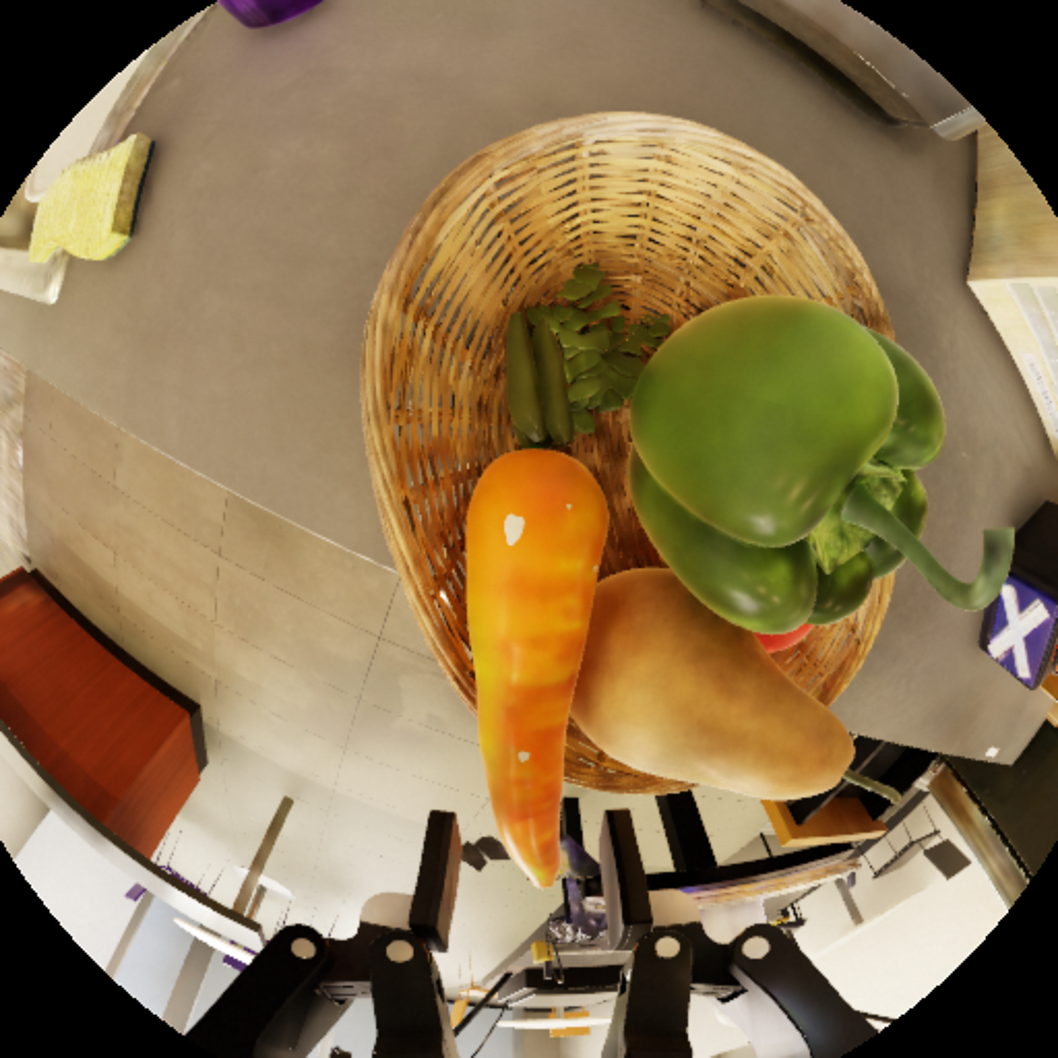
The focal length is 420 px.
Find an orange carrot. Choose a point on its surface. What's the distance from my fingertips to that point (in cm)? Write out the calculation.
Where the fingertips would meet: pixel (531, 824), depth: about 9.8 cm
Orange carrot: pixel (513, 598), depth: about 9.9 cm
Forward = object depth - fingertip depth = 9.9 - 9.8 = 0.1 cm
Right of the fingertips: about -0.4 cm
Down from the fingertips: about -6.6 cm
Total distance = sqrt(forward^2 + right^2 + down^2) = sqrt(0.1^2 + (-0.4)^2 + (-6.6)^2) = 6.6 cm
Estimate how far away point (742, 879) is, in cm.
44.8
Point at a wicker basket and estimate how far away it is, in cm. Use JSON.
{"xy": [391, 362], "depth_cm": 9.4}
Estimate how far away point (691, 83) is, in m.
0.099
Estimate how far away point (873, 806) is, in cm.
41.6
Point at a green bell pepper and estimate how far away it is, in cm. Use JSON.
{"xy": [736, 461], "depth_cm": 6.7}
